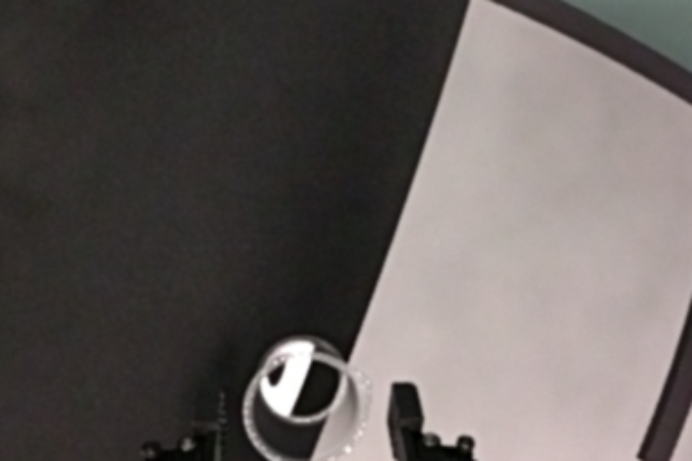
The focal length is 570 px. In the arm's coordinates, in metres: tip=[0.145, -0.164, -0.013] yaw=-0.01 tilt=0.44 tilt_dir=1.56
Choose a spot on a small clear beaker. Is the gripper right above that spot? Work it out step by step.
Small clear beaker: pixel (302, 402)
Going straight down, the gripper lands at: (304, 382)
Offset right in the image ≈ -0.001 m
Offset up in the image ≈ -0.008 m
Image right, in the arm's axes = (cos(yaw), sin(yaw)) = (cos(-0.01), sin(-0.01)) = (1.000, -0.010)
Image up, in the arm's axes = (-sin(yaw), cos(yaw)) = (0.010, 1.000)
Move = offset right × image right + offset up × image up = -0.001 × (1.000, -0.010) + (-0.008) × (0.010, 1.000) = (-0.001, -0.008) m
New position = tip + move = (0.145, -0.164) + (-0.001, -0.008) = (0.144, -0.172) m
Length of the move = √((-0.001)² + (-0.008)²) = 0.008 m
Lined up (within 0.02 m)? 0.008 < 0.02, so yes
